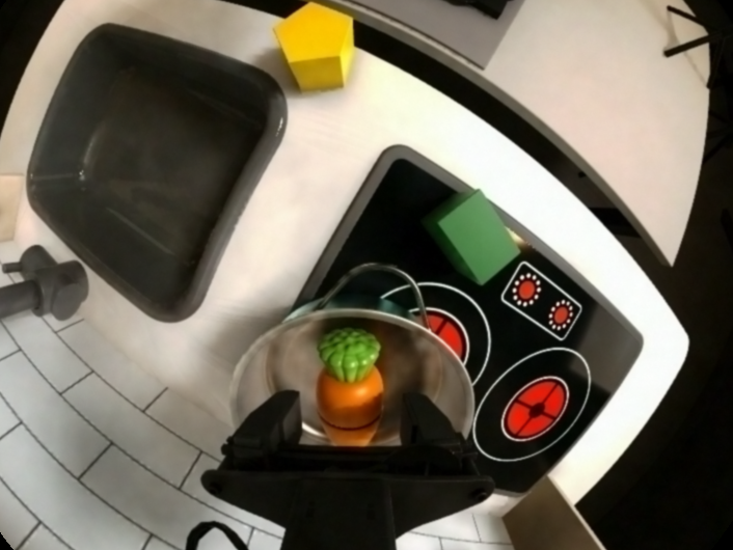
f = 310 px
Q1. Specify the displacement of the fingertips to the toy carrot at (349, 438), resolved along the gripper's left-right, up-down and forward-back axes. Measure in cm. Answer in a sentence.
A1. You'd move 0.1 cm left, 2.1 cm down and 0.5 cm forward.

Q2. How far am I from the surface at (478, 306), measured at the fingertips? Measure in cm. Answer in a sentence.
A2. The surface at (478, 306) is 9.6 cm away.

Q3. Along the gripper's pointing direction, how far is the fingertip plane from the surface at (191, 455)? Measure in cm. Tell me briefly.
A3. 0.7 cm ahead.

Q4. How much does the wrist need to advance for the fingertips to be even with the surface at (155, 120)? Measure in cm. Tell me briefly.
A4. Approx. 7.5 cm.

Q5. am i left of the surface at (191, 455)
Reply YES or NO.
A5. NO

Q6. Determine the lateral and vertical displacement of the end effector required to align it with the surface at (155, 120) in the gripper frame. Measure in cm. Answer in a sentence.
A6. Aligning the claw with the surface at (155, 120) in the gripper frame takes 17.9 cm left and 20.1 cm up.

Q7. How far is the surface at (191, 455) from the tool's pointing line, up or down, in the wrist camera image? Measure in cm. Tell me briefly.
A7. 4.9 cm down.

